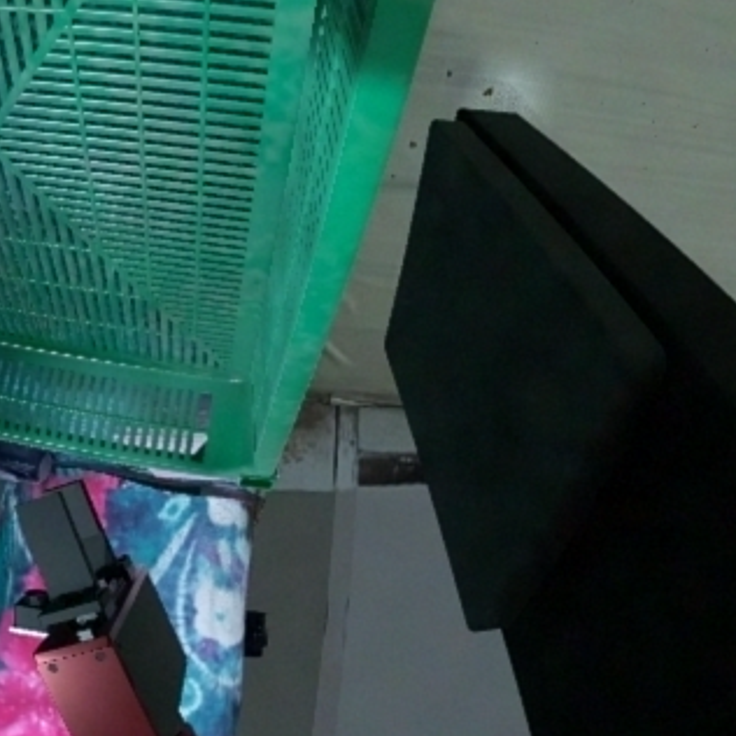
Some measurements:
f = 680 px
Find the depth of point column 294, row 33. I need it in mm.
192 millimetres

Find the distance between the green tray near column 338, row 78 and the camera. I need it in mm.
163 millimetres

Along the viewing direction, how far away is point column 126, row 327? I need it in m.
0.355 metres

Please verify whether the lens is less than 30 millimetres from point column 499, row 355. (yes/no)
No

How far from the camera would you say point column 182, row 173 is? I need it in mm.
248 millimetres

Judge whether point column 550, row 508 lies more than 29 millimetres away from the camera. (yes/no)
Yes

